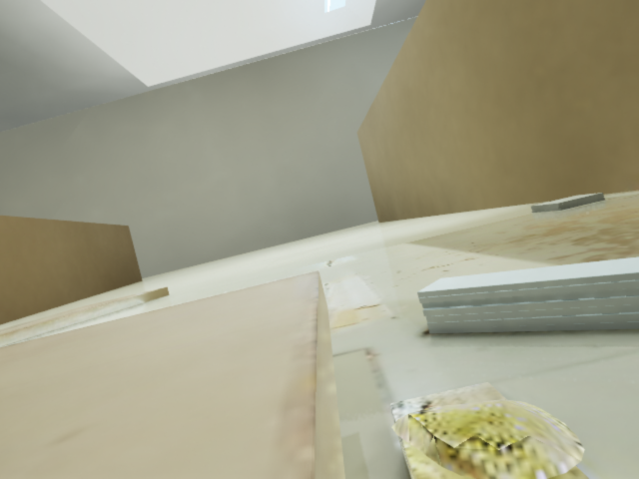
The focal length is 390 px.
The scene depth at point (496, 458) is 0.065 m.
The nearer to the camera, of point (635, 291) and the brown plank at (69, 315), is point (635, 291).
The picture puts point (537, 410) at a depth of 0.080 m.
Between point (451, 282) and point (584, 318), the one that comes first in depth is point (584, 318).
As far as I can tell, point (550, 301) is 0.161 m from the camera.
Point (531, 443) has a depth from the camera of 0.068 m.
In the real scene, point (550, 301) and the brown plank at (69, 315) are separated by 0.745 m, point to point.
